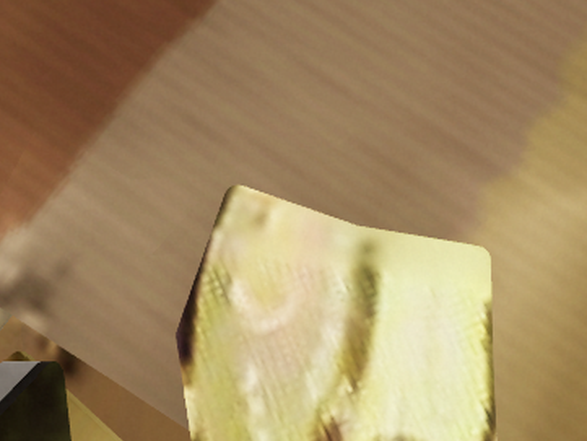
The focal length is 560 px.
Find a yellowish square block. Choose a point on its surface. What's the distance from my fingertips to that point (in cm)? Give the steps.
Where the fingertips would meet: pixel (352, 401), depth ≈ 8.8 cm
Yellowish square block: pixel (371, 355), depth ≈ 11.5 cm
Forward = object depth − fingertip depth = 11.5 − 8.8 = 2.7 cm
Right of the fingertips ≈ 0.8 cm
Down from the fingertips ≈ -0.3 cm
Straight-line distance = √(forward² + right² + down²) = √(2.7² + 0.8² + (-0.3)²) = 2.8 cm
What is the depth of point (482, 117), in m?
0.14
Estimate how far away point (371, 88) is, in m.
0.14
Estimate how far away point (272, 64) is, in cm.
13.9
